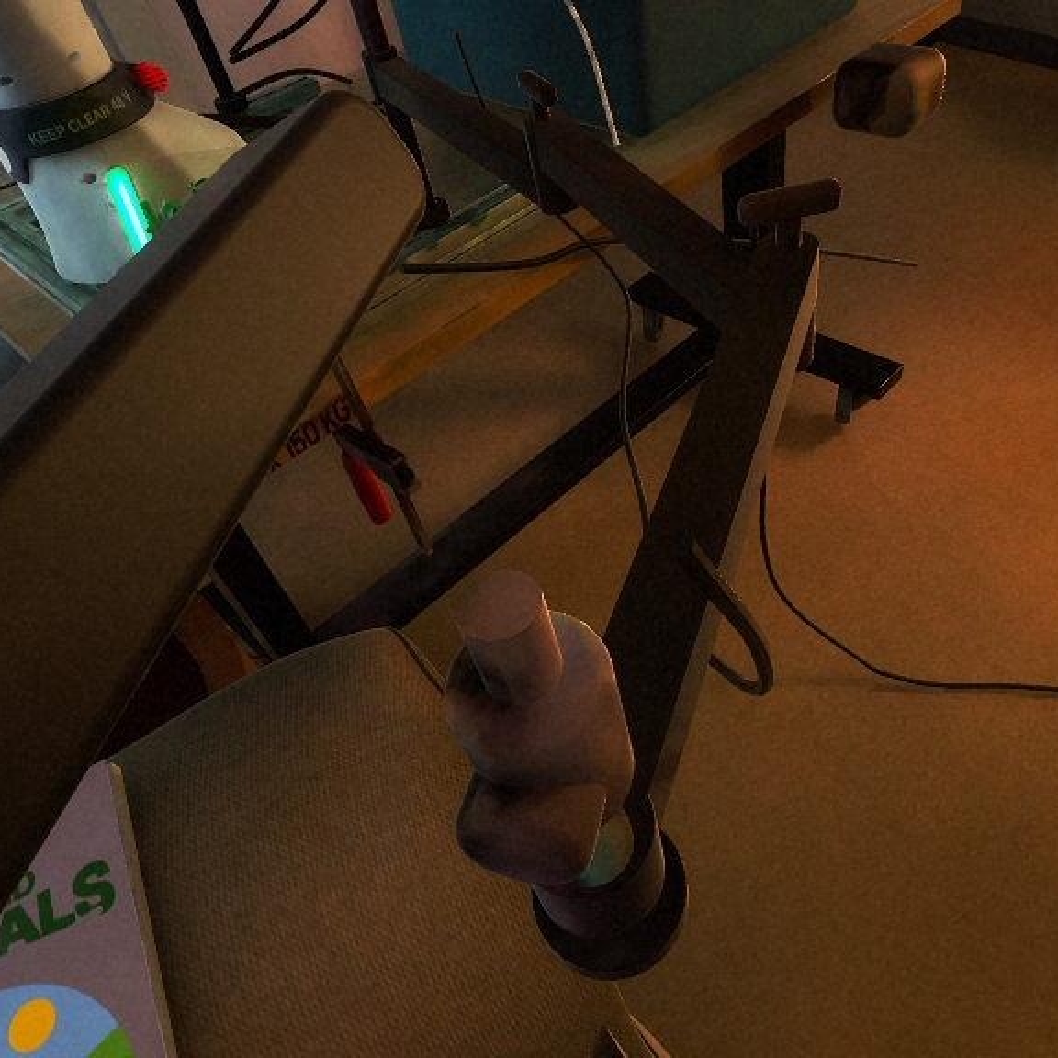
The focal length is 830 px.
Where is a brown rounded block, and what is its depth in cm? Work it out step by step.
Position in the image: (900, 85)
Opposite edges: (833, 83), (941, 96)
Size in pixels = sqrt((941 - 833)**2 + (96 - 83)**2) = 109 px
Physical size ~ 11.4 cm
Distance from the camera = focal length * physical size / size in pixels = 830 * 11.4 / 109 = 86.8 cm
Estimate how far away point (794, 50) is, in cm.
100.0
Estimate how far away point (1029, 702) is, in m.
1.166
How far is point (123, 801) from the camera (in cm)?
43.2
